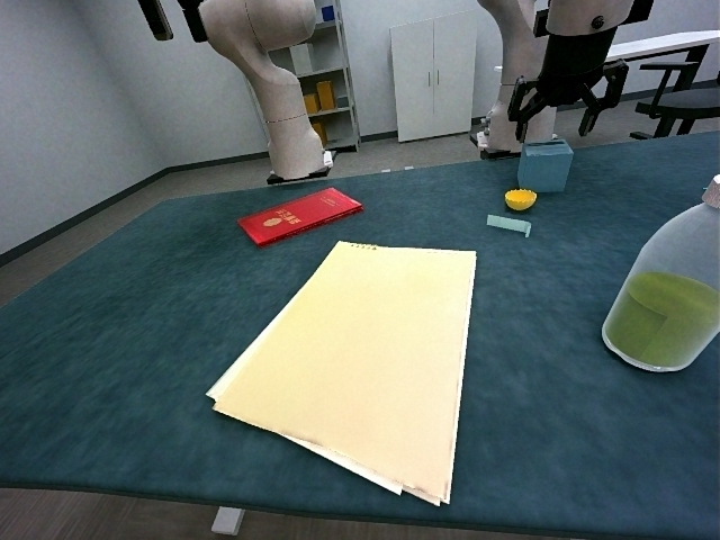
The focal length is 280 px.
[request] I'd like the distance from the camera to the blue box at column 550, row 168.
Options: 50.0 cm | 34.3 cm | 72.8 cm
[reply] 50.0 cm
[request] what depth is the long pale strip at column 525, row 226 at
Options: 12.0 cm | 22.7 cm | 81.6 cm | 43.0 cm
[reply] 43.0 cm
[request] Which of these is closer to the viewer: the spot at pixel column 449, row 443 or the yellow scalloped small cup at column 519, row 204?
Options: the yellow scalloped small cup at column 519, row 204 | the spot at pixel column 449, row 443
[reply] the spot at pixel column 449, row 443
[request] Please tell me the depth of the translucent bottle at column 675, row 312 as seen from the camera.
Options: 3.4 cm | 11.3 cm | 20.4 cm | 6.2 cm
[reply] 20.4 cm
